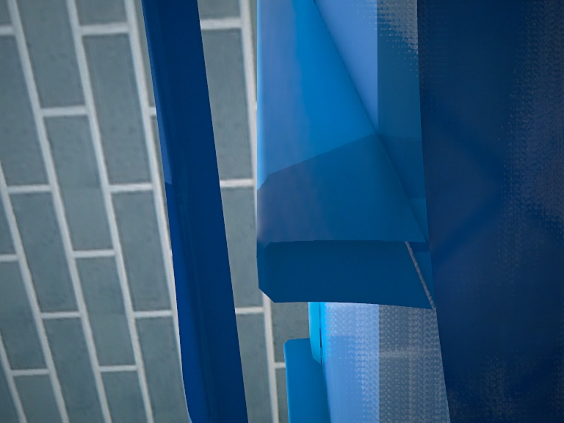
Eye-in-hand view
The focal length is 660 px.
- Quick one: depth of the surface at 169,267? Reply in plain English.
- It's 0.561 meters away.
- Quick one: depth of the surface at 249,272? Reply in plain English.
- It's 0.564 meters away.
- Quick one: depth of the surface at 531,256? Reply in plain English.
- It's 0.081 meters away.
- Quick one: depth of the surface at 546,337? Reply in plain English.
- It's 0.087 meters away.
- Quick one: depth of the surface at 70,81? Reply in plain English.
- It's 0.488 meters away.
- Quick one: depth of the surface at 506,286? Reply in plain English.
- It's 0.083 meters away.
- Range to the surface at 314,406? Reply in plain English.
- It's roughly 0.078 meters from the lens.
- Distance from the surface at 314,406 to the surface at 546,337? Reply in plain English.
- Estimated: 0.033 meters.
